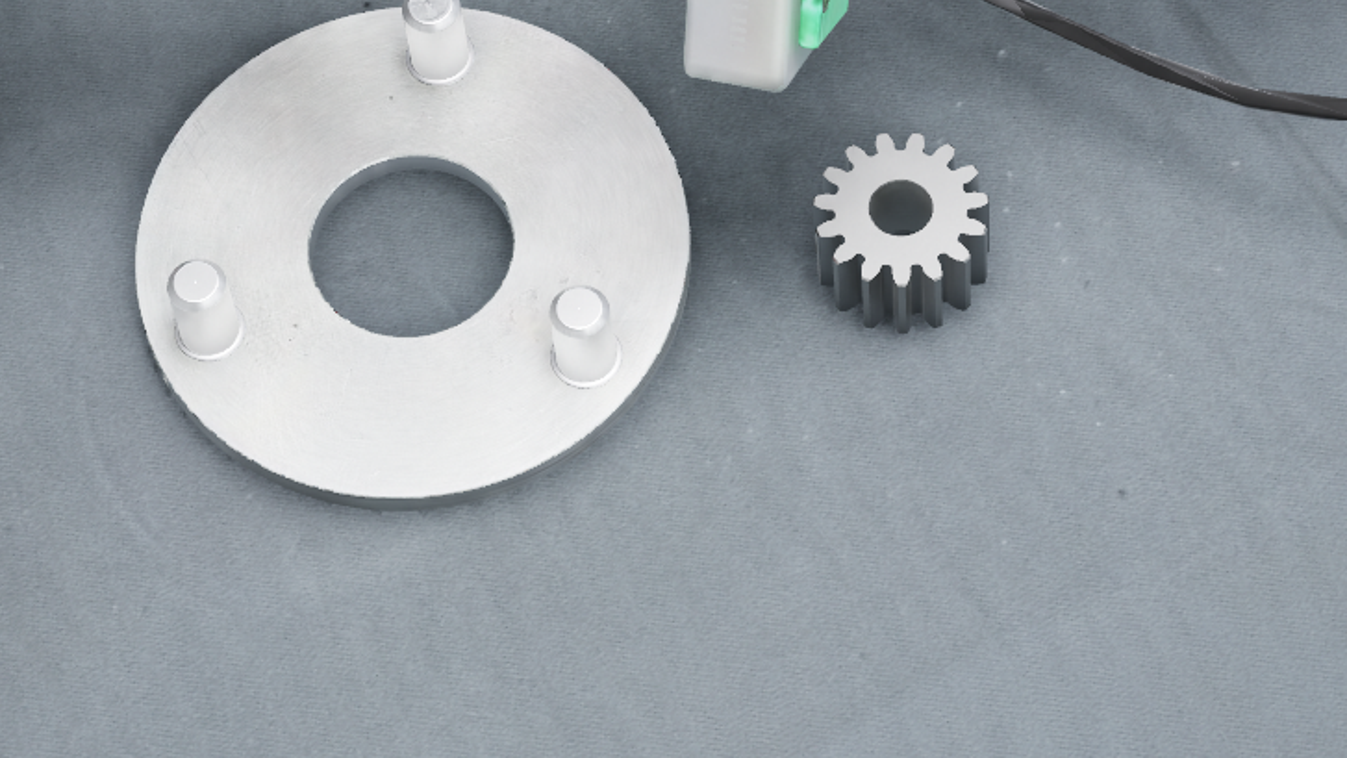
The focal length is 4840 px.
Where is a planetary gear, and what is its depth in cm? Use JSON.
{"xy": [964, 219], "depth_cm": 115.9}
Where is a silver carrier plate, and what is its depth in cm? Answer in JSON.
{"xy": [525, 390], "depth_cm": 116.8}
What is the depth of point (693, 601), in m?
1.144
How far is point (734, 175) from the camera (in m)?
1.201
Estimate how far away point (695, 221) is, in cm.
119.6
